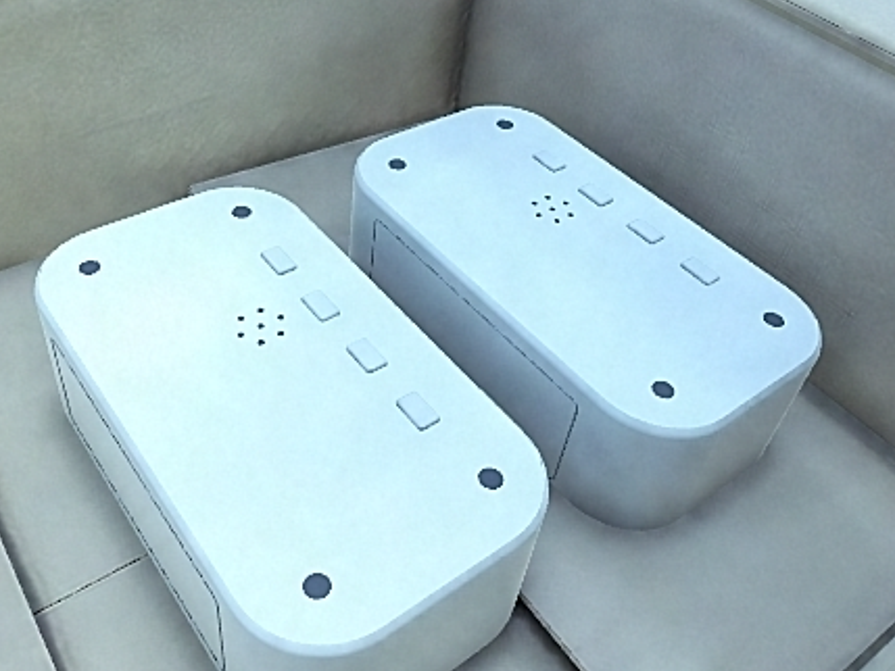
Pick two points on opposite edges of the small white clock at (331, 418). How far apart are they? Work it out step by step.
Physical size ≈ 8.3 cm
Edges: (138, 533), (444, 352)
Size in the image = √((444 - 138)² + (533 - 352)²) = 356 px
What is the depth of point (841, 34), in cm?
23.7
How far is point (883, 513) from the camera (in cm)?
24.9
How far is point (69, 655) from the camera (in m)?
0.207
